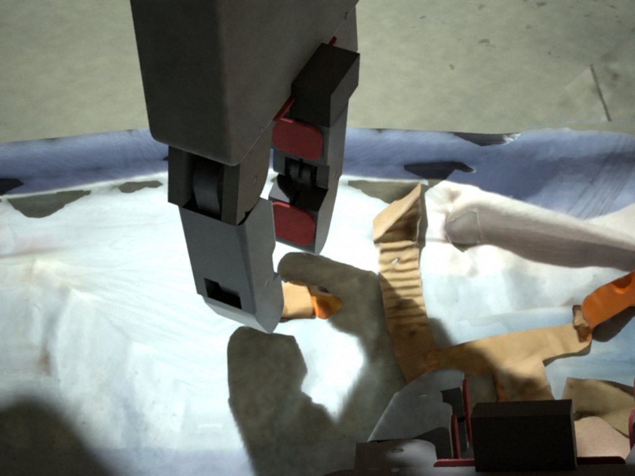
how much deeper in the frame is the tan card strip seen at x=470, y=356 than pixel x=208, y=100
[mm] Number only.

204

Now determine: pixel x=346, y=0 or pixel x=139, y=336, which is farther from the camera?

pixel x=139, y=336

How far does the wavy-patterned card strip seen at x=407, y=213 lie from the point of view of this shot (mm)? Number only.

698

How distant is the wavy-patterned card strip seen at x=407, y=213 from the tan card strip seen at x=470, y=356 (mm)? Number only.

121

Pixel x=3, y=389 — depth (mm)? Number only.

620

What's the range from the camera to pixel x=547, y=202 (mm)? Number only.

700

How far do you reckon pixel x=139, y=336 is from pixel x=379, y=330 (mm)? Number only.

164

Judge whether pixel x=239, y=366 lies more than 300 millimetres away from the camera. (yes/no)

Yes

